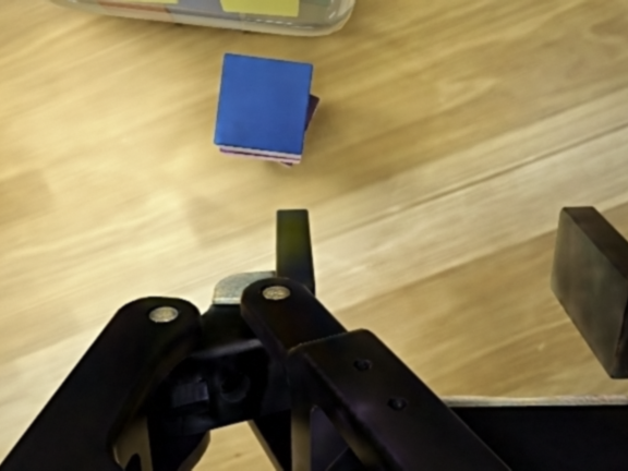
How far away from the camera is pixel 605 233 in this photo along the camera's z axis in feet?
0.507

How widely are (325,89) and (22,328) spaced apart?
14.8 cm

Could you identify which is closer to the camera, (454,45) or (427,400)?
(427,400)

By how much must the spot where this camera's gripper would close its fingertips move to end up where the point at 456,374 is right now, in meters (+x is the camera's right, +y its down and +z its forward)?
(0.028, 0.053, 0.113)

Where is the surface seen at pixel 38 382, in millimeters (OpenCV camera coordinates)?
(-106, 57, 282)

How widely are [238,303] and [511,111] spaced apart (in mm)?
183

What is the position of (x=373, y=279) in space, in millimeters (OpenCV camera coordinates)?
(23, 17, 285)

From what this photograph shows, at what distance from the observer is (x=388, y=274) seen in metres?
0.285

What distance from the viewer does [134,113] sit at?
0.278m

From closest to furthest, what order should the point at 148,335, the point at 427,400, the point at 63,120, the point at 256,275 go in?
1. the point at 427,400
2. the point at 148,335
3. the point at 256,275
4. the point at 63,120

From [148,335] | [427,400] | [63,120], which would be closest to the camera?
[427,400]

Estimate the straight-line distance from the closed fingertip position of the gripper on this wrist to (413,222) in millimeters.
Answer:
109

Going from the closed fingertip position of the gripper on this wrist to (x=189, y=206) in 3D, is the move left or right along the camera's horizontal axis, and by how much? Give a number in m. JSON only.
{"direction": "left", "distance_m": 0.075}

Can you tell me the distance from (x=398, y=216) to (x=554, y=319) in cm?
7.2

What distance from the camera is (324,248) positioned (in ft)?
0.929

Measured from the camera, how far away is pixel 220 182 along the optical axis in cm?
28.0

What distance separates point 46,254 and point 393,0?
16.3cm

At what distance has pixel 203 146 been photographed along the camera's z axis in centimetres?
27.9

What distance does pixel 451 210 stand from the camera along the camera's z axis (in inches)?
11.19

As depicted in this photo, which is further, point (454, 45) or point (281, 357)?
point (454, 45)

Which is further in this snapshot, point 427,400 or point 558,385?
point 558,385

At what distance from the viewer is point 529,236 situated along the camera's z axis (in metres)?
0.286

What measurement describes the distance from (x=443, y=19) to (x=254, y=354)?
196 millimetres

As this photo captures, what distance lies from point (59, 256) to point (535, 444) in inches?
8.85

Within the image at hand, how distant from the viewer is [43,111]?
0.277 metres

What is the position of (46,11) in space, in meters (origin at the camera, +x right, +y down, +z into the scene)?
(-0.101, -0.084, 0.274)

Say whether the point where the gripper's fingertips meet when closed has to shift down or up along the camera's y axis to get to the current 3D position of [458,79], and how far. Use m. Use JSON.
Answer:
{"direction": "up", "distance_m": 0.060}
